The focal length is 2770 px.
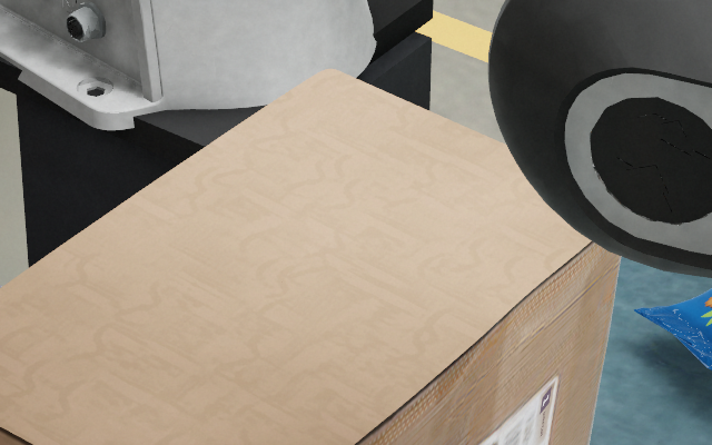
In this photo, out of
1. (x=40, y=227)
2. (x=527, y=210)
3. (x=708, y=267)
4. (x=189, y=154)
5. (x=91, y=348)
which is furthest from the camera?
(x=40, y=227)

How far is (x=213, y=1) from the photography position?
1.22 meters

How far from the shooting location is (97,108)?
1.23 metres

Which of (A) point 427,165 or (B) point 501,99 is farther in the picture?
(A) point 427,165

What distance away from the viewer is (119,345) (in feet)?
2.81

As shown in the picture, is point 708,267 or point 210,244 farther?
point 210,244

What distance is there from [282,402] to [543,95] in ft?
0.81

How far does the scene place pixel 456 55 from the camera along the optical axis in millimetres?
2743

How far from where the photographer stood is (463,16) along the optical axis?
2805 millimetres

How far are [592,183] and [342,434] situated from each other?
0.755 ft

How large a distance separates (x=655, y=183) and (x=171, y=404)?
0.864 feet

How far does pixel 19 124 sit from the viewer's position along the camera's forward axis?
4.292 feet

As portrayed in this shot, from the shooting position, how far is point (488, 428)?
0.91 m

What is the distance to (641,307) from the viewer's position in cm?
111.1

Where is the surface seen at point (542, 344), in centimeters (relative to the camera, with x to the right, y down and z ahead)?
(6.2, 4.0, 91.9)

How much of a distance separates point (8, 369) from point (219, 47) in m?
0.41

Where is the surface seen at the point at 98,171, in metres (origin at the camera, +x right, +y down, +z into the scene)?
(-0.120, -0.024, 1.290)

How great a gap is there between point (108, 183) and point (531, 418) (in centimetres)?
40.2

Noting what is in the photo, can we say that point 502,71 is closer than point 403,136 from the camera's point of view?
Yes

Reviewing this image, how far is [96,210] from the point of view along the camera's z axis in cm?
130.5

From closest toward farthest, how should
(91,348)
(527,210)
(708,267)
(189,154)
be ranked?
1. (708,267)
2. (91,348)
3. (527,210)
4. (189,154)

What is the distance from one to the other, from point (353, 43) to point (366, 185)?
1.120ft

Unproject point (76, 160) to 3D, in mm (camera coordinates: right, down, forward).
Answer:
(-131, -29, 1296)
